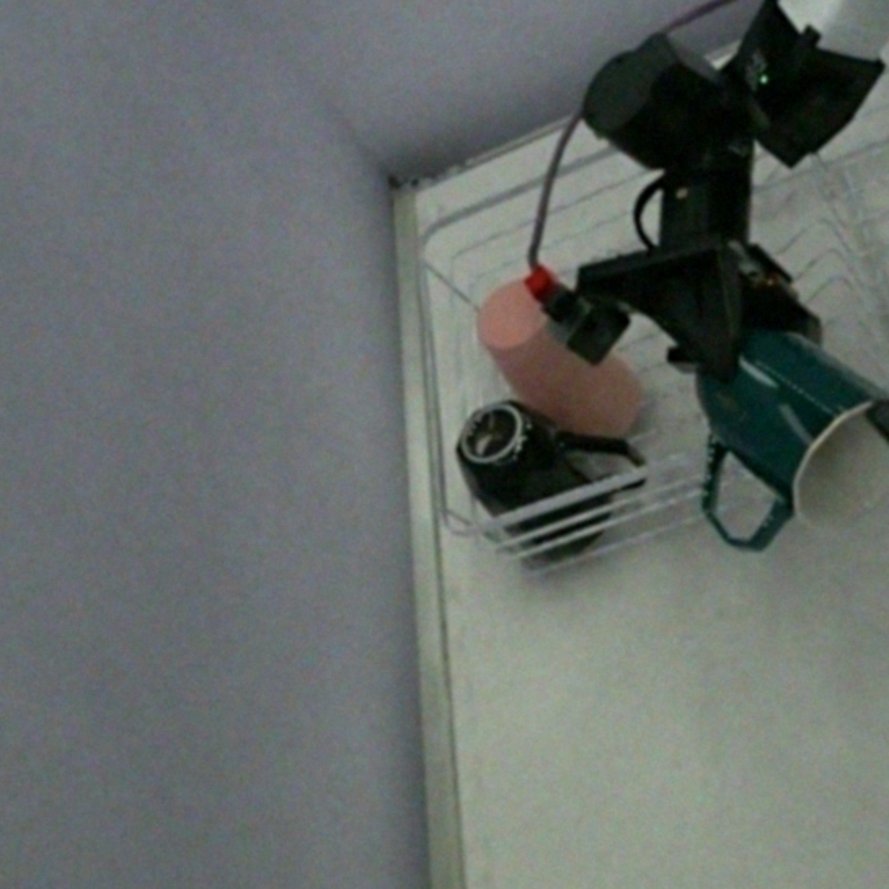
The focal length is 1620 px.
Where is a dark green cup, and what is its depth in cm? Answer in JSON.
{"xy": [760, 420], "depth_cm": 89.0}
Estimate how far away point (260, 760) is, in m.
1.00
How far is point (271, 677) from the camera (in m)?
1.05
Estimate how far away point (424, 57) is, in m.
1.47
